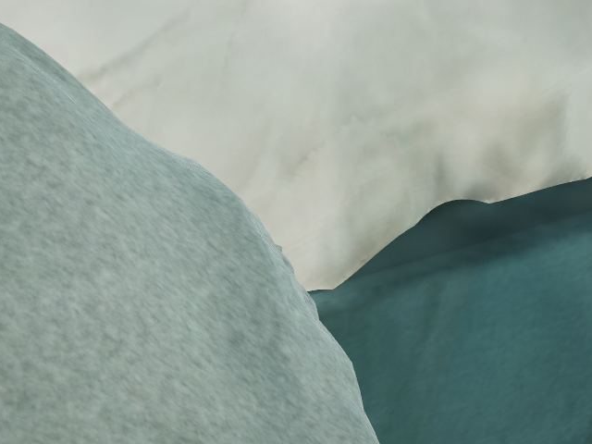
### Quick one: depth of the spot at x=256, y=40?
The camera depth at the spot at x=256, y=40 is 83.5 centimetres.

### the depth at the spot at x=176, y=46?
The camera depth at the spot at x=176, y=46 is 81.7 centimetres.

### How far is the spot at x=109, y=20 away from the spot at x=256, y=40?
The spot at x=109, y=20 and the spot at x=256, y=40 sit about 7.8 centimetres from each other.

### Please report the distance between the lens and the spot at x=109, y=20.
As far as I can tell, the spot at x=109, y=20 is 79.4 centimetres from the camera.

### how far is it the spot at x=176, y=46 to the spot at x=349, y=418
Going straight from the spot at x=176, y=46 to the spot at x=349, y=418 covers 40.6 centimetres.

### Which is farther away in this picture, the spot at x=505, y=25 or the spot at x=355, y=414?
Between the spot at x=505, y=25 and the spot at x=355, y=414, the one lying at greater depth is the spot at x=505, y=25.

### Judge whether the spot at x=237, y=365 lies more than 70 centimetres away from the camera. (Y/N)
N

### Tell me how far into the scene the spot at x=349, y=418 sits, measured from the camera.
The spot at x=349, y=418 sits 43.8 centimetres from the camera.

